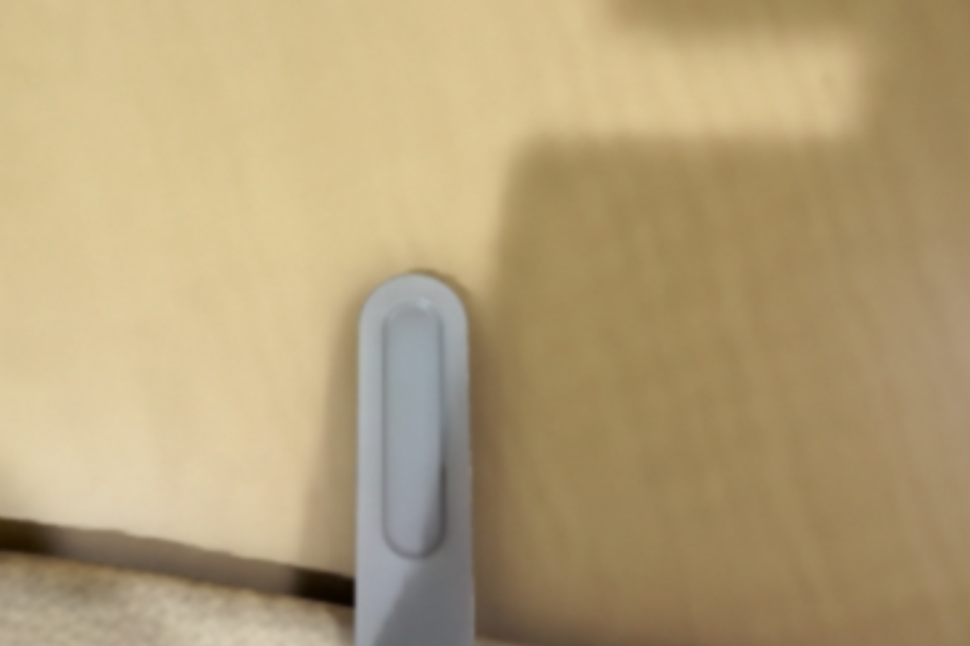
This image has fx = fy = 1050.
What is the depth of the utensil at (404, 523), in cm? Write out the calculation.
True size ~ 1.9 cm
Endpoints: (355, 523), (471, 523)
Apparent size = 471 - 355 = 116 px
Depth = focal length * true size / apparent size = 1050 * 1.9 / 116 = 17.2 cm
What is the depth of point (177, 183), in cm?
18.8
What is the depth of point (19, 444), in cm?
18.5
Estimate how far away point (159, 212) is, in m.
0.187
